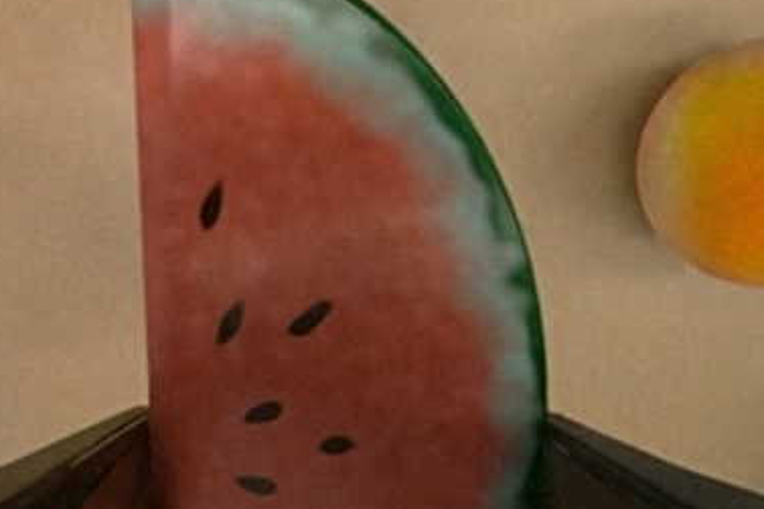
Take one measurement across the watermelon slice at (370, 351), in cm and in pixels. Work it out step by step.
Actual size: about 5.8 cm
Opposite edges: (146, 361), (544, 344)
Size in pixels = sqrt((544 - 146)^2 + (361 - 344)^2) = 398 px
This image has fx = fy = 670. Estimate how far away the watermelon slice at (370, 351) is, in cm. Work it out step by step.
Distance from the camera = focal length * actual size / size in pixels = 670 * 5.8 / 398 = 9.8 cm
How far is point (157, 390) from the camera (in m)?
0.101
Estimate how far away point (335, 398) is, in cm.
10.0
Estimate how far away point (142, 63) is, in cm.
8.7
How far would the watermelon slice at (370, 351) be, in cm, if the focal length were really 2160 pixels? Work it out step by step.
Distance from the camera = focal length * actual size / size in pixels = 2160 * 5.8 / 398 = 31.5 cm
